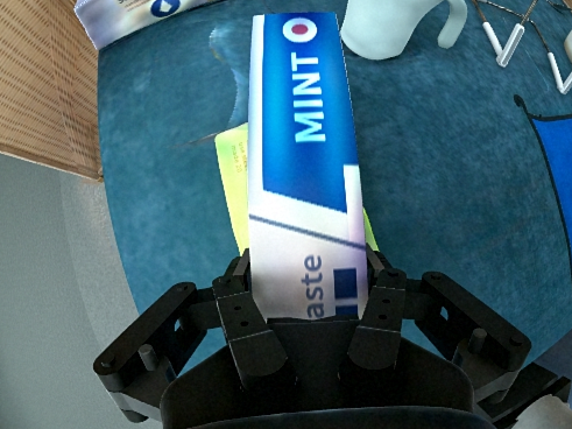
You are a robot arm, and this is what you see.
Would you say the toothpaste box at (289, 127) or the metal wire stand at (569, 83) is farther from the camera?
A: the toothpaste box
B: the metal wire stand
B
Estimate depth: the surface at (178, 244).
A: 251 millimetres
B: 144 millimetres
A
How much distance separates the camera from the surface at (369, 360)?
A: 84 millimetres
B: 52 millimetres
B
